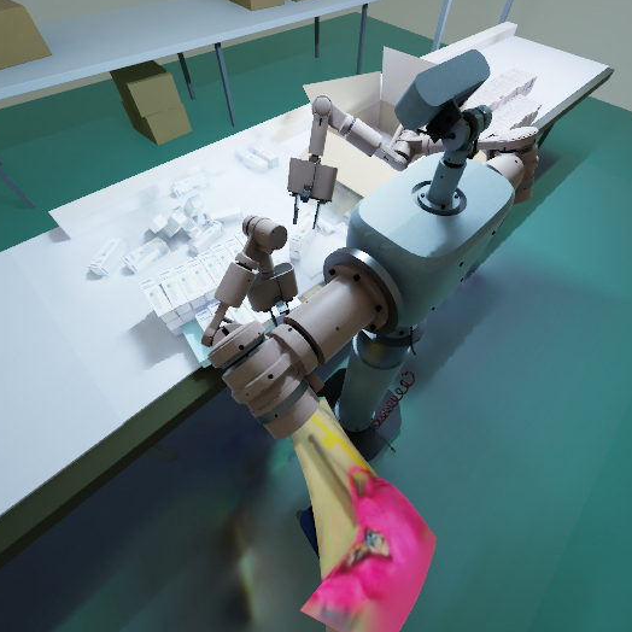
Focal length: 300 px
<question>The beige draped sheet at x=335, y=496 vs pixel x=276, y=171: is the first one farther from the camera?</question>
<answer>No.</answer>
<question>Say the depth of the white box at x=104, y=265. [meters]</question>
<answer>1.152 meters.</answer>
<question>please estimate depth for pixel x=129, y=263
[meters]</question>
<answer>Maybe 1.144 meters.</answer>
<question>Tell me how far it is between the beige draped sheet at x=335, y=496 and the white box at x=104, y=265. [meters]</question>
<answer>About 1.144 meters, straight-line.</answer>
